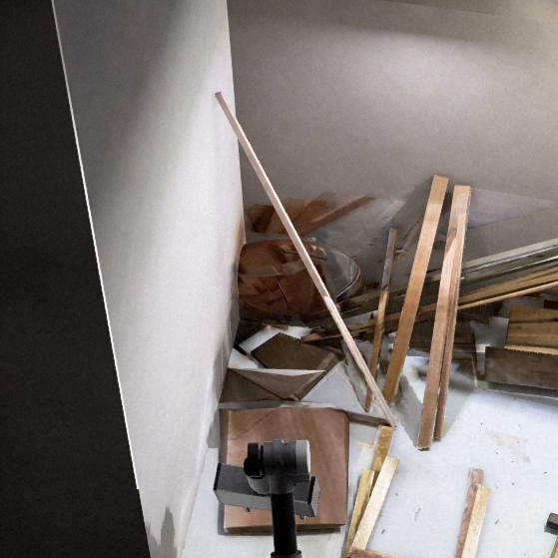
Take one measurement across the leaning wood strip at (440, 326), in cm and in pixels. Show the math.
Real span ≈ 45.0 cm
Endpoints: (423, 446), (462, 185)
Span in the image = sqrt((462 - 423)^2 + (446 - 185)^2) = 264 px
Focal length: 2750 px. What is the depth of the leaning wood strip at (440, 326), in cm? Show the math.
Distance from the camera = focal length * real span / span in the image = 2750 * 45.0 / 264 = 468.8 cm
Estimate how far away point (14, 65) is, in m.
3.254
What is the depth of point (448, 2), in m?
4.105
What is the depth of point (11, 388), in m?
3.908
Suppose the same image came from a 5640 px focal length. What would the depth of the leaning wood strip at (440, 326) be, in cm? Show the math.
Distance from the camera = focal length * real span / span in the image = 5640 * 45.0 / 264 = 961.4 cm
